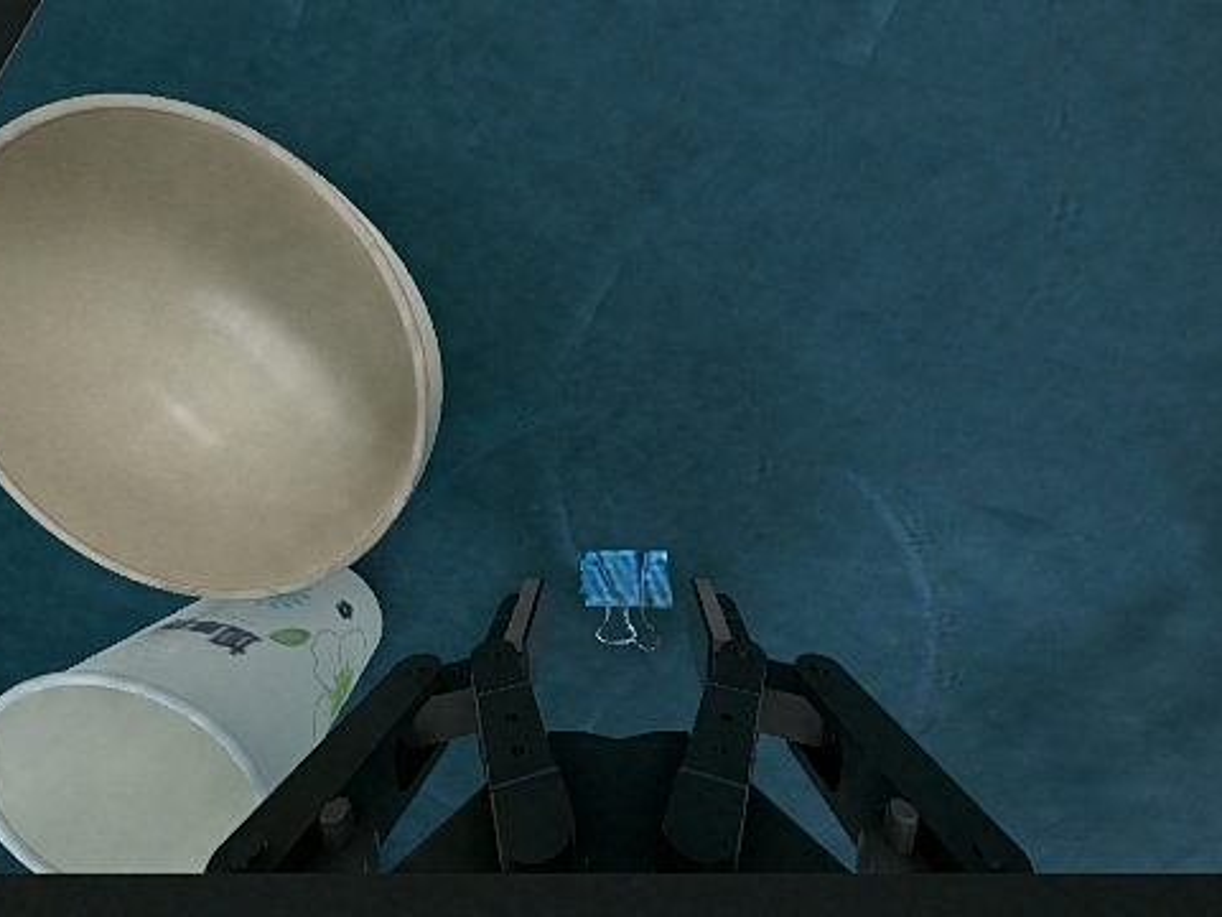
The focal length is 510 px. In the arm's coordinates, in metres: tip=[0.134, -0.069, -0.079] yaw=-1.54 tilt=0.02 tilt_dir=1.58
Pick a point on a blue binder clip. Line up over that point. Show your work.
Blue binder clip: pixel (594, 579)
Spot straight below the gripper: (617, 598)
Offset right in the image ≈ -0.009 m
Offset up in the image ≈ 0.005 m
Image right, in the arm's axes = (cos(yaw), sin(yaw)) = (cos(-1.54), sin(-1.54)) = (0.031, -1.000)
Image up, in the arm's axes = (-sin(yaw), cos(yaw)) = (1.000, 0.031)
Move = offset right × image right + offset up × image up = -0.009 × (0.031, -1.000) + 0.005 × (1.000, 0.031) = (0.005, 0.009) m
Goal = tip + move = (0.134, -0.069) + (0.005, 0.009) = (0.139, -0.060) m
Length of the move = √(0.005² + 0.009²) = 0.010 m
Lined up to begin with (within 0.02 m)? 0.010 < 0.02, so yes
